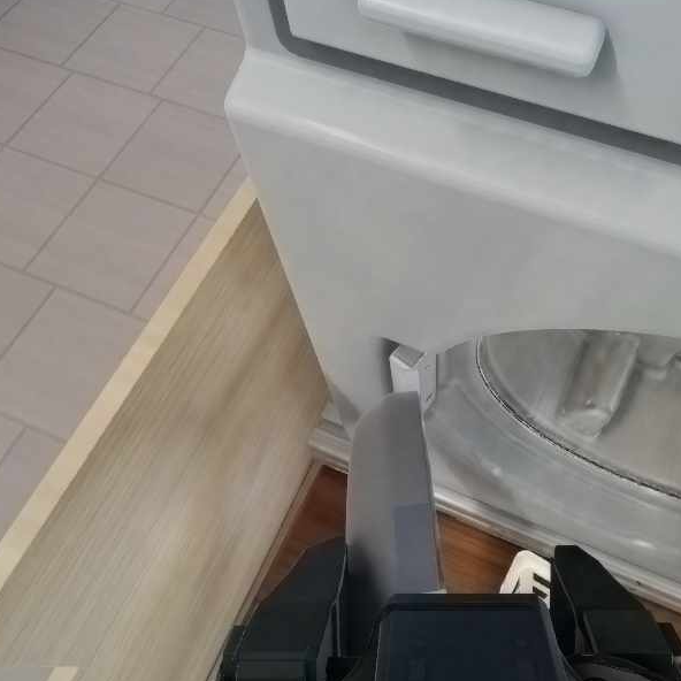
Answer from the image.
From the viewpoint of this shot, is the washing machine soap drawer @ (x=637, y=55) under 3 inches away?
No.
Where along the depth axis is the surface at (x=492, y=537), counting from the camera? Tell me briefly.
19.3 inches, roughly.
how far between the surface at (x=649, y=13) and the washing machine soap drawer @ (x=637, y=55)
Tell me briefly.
Approximately 0.4 inches.
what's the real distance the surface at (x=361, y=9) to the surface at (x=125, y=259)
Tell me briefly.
approx 65.3 inches
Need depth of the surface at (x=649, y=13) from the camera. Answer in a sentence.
It's roughly 4.4 inches from the lens.
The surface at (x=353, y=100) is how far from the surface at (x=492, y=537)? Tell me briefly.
~15.4 inches
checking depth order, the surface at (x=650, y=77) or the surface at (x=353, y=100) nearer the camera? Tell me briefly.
Should be the surface at (x=650, y=77).
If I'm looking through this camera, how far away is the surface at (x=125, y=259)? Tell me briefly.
Roughly 66.9 inches from the viewpoint.
